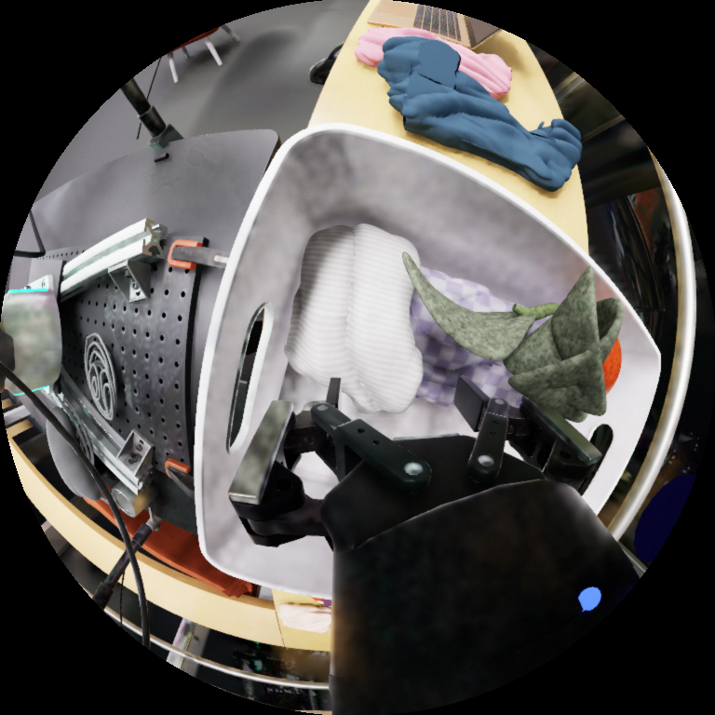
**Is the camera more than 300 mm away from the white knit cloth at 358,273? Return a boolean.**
false

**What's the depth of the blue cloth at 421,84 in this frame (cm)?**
Roughly 15.3 cm.

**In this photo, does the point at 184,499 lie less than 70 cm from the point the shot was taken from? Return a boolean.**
true

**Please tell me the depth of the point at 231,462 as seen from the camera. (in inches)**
Somewhere near 5.8 in.

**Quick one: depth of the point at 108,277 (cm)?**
I'd estimate 18.9 cm.

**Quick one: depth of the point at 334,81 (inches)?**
7.5 in or so.

